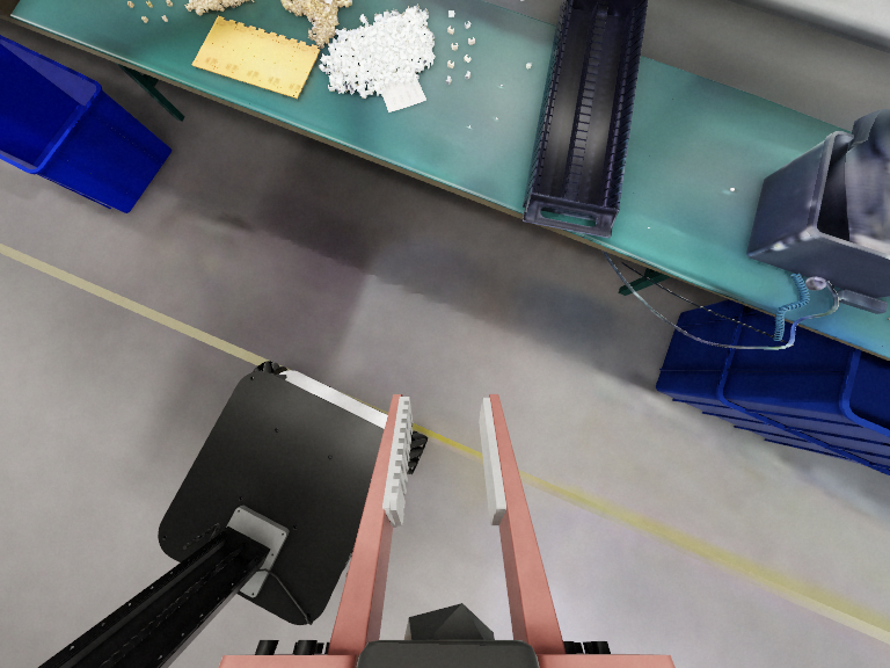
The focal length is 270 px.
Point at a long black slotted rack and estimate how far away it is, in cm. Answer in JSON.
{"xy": [595, 126], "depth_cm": 46.4}
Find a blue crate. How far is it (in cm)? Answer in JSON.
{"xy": [86, 150], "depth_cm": 105.7}
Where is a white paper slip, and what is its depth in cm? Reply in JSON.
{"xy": [393, 95], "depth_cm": 47.5}
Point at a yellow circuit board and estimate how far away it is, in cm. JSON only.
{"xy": [265, 57], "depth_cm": 48.1}
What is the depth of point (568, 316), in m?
1.198
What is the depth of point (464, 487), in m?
1.109
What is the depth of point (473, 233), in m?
1.248
